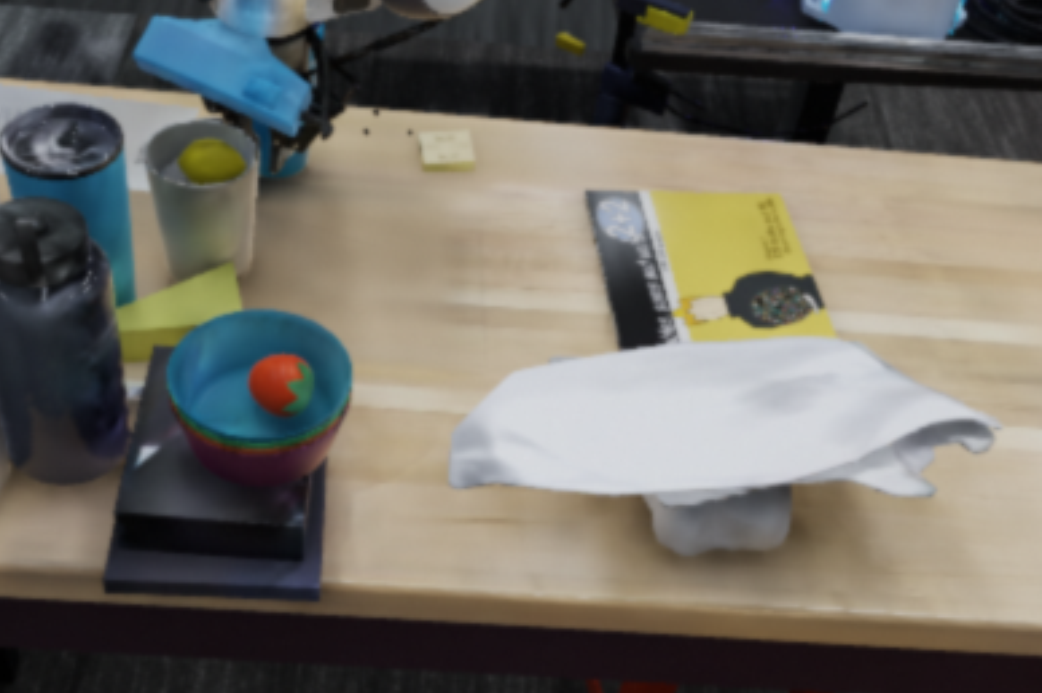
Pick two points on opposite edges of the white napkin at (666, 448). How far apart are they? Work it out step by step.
Physical span ≈ 38.1 cm
Opposite edges: (448, 460), (993, 432)
Apparent span = √((993 − 448)² + (460 − 432)²) = 546 px
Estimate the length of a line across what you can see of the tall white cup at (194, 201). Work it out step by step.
Physical span ≈ 8.0 cm
Opposite edges: (153, 201), (255, 201)
Apparent span = 255 − 153 = 102 px
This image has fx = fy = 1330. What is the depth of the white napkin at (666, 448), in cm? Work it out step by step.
Depth = focal length × physical span ÷ apparent span = 1330 × 38.1 ÷ 546 = 92.8 cm
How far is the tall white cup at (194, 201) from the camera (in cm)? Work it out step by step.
Depth = focal length × physical span ÷ apparent span = 1330 × 8.0 ÷ 102 = 104.3 cm
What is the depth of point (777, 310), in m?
1.167
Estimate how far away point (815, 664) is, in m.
1.024
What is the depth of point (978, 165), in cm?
137.1
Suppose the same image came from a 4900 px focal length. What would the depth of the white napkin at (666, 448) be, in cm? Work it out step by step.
Depth = focal length × physical span ÷ apparent span = 4900 × 38.1 ÷ 546 = 341.9 cm
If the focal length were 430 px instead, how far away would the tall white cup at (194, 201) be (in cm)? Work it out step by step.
Depth = focal length × physical span ÷ apparent span = 430 × 8.0 ÷ 102 = 33.7 cm
